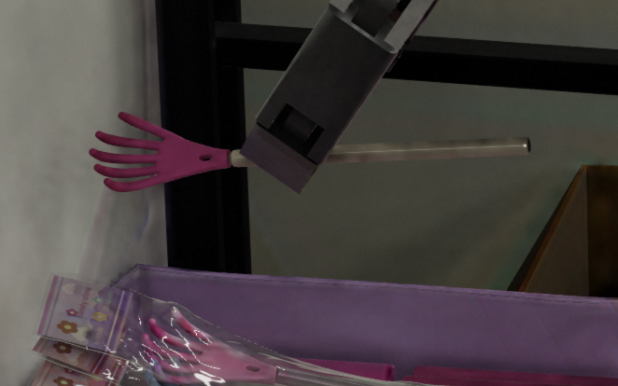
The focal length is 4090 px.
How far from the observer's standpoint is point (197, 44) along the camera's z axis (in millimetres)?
2022

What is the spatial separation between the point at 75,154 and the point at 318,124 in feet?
0.722

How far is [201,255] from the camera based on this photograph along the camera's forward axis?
6.760 feet

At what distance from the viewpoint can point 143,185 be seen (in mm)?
1878

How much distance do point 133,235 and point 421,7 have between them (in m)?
0.375

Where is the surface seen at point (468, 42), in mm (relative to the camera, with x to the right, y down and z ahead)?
(78, -74, 2005)

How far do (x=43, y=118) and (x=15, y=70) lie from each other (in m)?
0.042

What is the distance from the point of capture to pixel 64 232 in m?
1.970

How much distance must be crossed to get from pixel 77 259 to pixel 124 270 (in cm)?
7.0

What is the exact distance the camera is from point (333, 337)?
2045 mm

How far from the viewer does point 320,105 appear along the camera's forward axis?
1.776 m

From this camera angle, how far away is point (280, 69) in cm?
202.3

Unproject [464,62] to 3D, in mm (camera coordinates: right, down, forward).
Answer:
(75, -64, 1986)

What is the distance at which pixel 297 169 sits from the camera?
5.958ft
